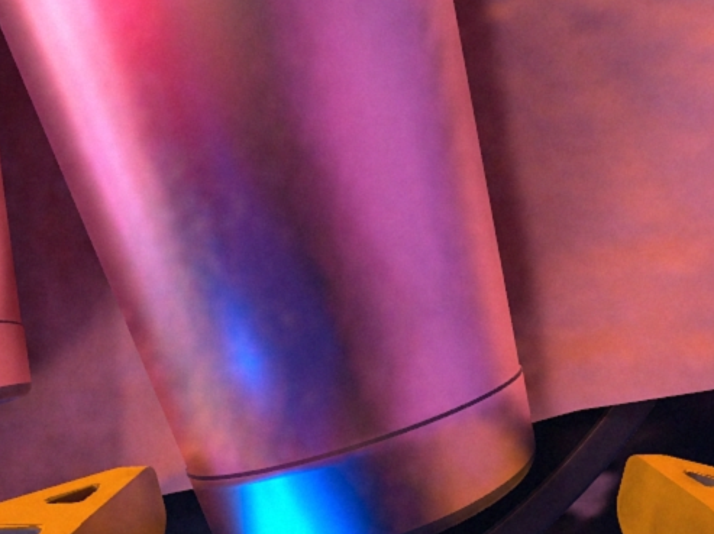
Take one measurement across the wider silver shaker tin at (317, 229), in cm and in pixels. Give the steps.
True span ≈ 5.8 cm
Endpoints: (103, 269), (489, 197)
Apparent span = sqrt((489 - 103)^2 + (269 - 197)^2) = 393 px
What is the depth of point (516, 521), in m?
0.122
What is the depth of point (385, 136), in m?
0.074
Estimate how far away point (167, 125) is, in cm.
6.9
